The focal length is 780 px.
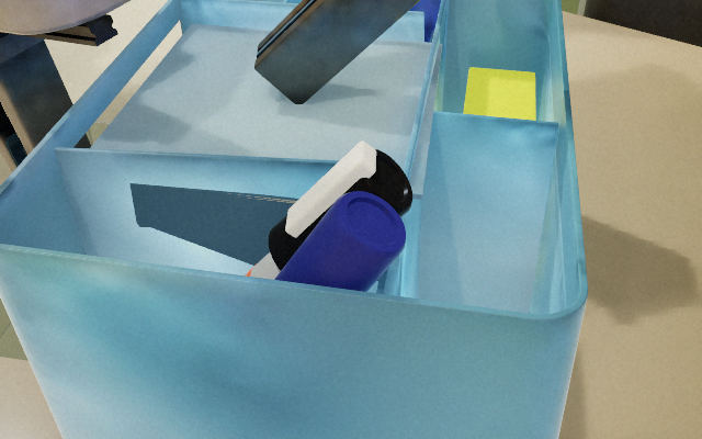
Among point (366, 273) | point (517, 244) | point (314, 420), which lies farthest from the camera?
point (517, 244)

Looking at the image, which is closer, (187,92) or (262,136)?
(262,136)

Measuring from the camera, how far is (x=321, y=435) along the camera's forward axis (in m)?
0.199

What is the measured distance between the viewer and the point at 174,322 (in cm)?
18.1

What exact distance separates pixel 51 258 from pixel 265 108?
9.1cm

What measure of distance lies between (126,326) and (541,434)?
10.3 cm

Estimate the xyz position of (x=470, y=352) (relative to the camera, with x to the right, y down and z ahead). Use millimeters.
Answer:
(26, 29, 171)

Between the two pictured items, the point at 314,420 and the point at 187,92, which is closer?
the point at 314,420

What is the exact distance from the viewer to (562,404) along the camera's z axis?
0.608 ft

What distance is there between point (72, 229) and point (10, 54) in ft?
0.173

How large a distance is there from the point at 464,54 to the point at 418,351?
0.632 feet

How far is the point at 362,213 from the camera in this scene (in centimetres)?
16.8

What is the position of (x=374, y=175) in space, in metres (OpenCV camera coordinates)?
(0.005, -0.010, 0.181)

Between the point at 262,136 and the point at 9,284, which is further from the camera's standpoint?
the point at 262,136

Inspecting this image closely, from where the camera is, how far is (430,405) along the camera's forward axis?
18.4 cm

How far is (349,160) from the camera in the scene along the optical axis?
0.179m

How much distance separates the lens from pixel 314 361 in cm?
18.1

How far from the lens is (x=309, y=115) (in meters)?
0.239

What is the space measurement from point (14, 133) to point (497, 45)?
7.62 inches

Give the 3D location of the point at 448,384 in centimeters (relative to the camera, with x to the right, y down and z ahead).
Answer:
(2.2, 3.8, 17.8)

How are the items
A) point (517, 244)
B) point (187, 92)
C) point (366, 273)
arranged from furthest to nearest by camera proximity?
point (517, 244) → point (187, 92) → point (366, 273)

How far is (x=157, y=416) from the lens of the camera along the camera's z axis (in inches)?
8.11

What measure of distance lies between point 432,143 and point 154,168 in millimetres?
91
